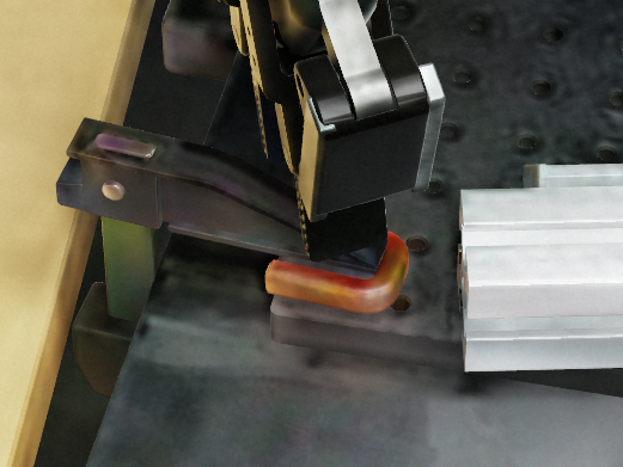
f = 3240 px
which farther the spot at (156,115) vs the spot at (11,44):
The spot at (156,115).
estimated 3D distance, the spot at (399,232) to the spot at (555,60):
93 mm.
distance camera to the spot at (71,155):
974 mm.
the spot at (399,232) distance from viewpoint:
995 mm.
the spot at (555,60) distance from lens:
1048 mm.
farthest of the spot at (300,354) and the spot at (162,96):
The spot at (162,96).
Euclidean the spot at (156,115)–the spot at (300,354):
1193 mm.
